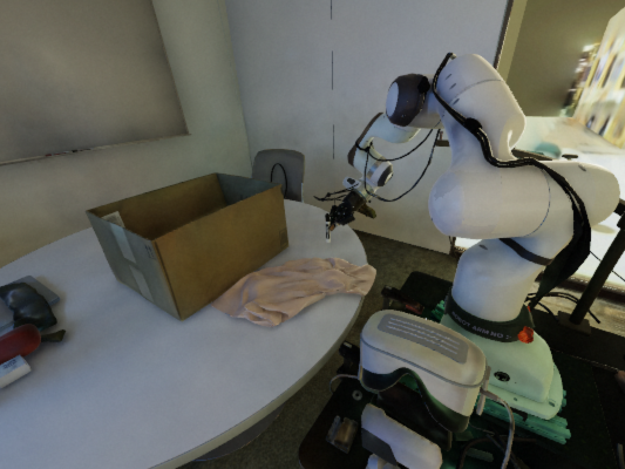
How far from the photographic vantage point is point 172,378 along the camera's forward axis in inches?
23.53

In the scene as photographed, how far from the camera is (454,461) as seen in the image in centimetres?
40.6

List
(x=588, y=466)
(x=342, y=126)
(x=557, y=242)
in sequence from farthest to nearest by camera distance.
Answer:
(x=342, y=126) → (x=588, y=466) → (x=557, y=242)

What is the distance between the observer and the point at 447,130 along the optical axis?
0.451 metres

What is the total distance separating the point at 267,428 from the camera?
1.143 metres

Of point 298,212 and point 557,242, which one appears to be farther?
point 298,212

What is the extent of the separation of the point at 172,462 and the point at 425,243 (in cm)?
224.5

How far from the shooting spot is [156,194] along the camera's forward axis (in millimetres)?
945

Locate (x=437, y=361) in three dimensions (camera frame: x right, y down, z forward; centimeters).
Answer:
(16.0, 16.1, 32.0)

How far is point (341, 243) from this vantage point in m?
1.070

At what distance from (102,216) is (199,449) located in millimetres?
703

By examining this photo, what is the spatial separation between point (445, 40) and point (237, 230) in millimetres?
1849

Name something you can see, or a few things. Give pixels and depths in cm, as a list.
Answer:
- cardboard box [154, 246]: 63.2 cm
- headset [423, 354]: 33.0 cm
- pink cloth [312, 278]: 85.9 cm

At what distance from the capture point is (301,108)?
8.229 feet

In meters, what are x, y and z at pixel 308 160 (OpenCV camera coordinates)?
(-0.024, -0.771, 2.709)

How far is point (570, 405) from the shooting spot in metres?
0.448

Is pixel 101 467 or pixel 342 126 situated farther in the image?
pixel 342 126

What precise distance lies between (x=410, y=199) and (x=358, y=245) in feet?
4.565
